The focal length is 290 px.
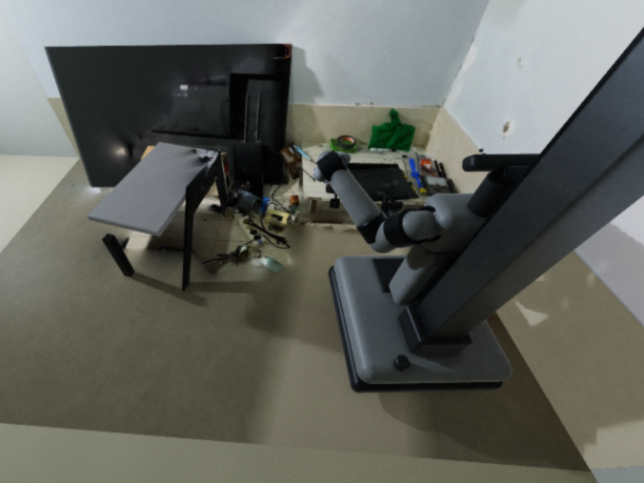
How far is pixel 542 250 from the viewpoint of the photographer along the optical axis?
652 millimetres

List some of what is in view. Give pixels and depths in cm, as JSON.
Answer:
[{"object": "black panel", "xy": [242, 153], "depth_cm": 155.4}, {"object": "green bag", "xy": [394, 133], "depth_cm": 174.8}]

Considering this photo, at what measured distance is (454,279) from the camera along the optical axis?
0.83 m

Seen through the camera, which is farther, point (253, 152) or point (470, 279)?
point (253, 152)

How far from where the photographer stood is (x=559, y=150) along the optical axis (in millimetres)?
573

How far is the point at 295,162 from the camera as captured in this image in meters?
1.67

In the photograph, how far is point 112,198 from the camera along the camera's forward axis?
957 mm

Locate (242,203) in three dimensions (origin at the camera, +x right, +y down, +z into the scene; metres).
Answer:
(-0.463, -0.210, 1.529)

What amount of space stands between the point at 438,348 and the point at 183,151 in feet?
4.03

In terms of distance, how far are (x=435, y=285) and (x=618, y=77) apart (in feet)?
1.83

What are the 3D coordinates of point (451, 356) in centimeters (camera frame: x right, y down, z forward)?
(36.5, 35.4, 101.7)

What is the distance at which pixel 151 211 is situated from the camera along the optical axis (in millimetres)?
948

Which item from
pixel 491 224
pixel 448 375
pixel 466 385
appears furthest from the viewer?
pixel 466 385

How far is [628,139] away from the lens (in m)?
0.49

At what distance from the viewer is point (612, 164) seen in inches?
19.95

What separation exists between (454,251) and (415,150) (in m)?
1.11

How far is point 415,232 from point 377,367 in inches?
17.21

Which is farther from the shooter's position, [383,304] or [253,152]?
[253,152]
